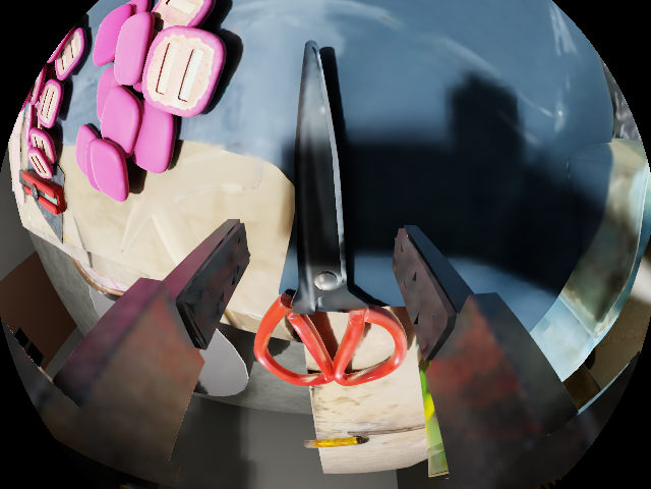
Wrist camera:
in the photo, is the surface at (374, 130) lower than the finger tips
no

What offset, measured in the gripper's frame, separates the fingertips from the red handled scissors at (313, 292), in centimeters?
left by 0.4, then down by 3.5, then forward by 1.7

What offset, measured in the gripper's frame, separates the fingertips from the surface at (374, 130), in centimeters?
right by 2.0, then up by 3.6, then forward by 2.6

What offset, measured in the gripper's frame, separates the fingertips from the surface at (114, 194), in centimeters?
left by 13.0, then up by 1.6, then forward by 3.3

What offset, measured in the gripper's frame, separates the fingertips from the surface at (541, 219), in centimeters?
right by 10.3, then up by 1.0, then forward by 0.8

